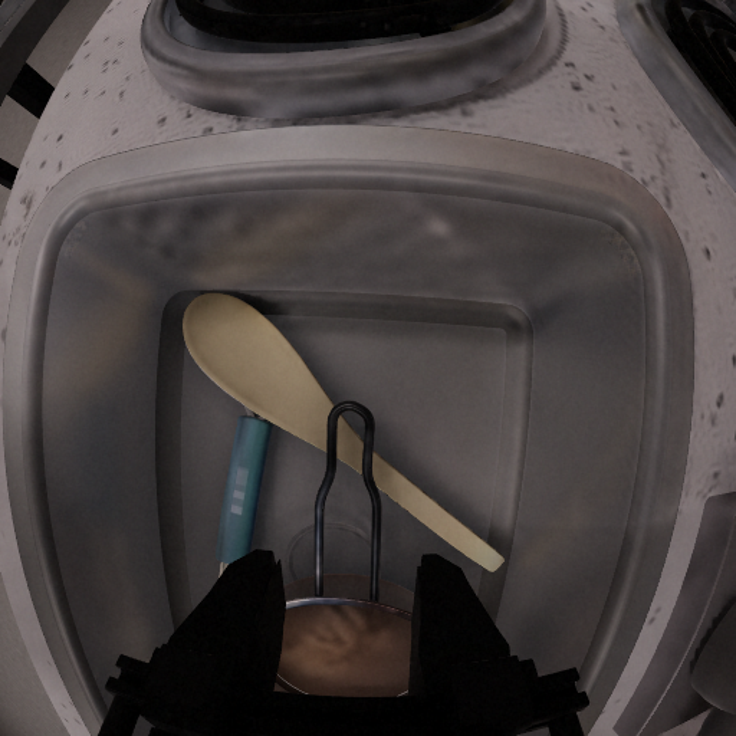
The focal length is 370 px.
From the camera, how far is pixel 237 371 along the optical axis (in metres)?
0.132

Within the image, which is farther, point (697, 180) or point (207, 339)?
point (207, 339)

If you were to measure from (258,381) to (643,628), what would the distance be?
0.152 meters

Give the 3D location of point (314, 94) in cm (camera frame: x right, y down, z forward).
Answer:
(-1.2, -5.9, 6.5)

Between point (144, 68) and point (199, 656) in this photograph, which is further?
point (144, 68)

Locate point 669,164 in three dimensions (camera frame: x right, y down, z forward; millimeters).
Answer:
(86, -58, 70)

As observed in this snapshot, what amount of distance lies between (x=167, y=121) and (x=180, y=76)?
0.047 ft

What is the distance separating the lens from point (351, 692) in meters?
0.132

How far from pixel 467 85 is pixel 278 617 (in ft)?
0.460

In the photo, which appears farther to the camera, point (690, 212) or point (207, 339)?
point (207, 339)

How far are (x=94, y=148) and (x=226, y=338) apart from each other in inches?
3.30

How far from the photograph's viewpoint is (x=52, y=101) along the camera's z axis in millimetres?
78

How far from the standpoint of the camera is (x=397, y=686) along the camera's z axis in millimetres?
132

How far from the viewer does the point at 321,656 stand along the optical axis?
0.437 ft

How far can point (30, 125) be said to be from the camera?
2.436ft

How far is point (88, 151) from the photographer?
7.6cm

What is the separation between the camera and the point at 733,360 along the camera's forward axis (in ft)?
0.222
